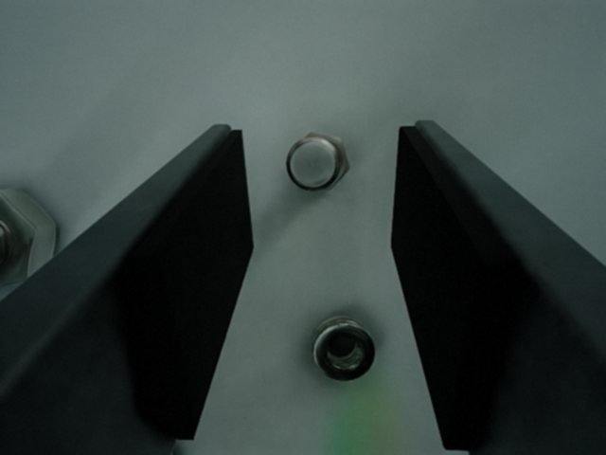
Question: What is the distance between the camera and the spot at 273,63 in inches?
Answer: 5.1

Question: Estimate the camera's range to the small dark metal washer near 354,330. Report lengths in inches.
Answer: 5.2

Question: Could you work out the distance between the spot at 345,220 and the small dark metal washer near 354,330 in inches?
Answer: 1.4

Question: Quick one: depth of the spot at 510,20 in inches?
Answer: 4.8

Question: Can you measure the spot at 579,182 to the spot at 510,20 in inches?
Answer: 2.1

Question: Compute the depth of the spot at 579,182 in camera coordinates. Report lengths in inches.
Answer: 5.1

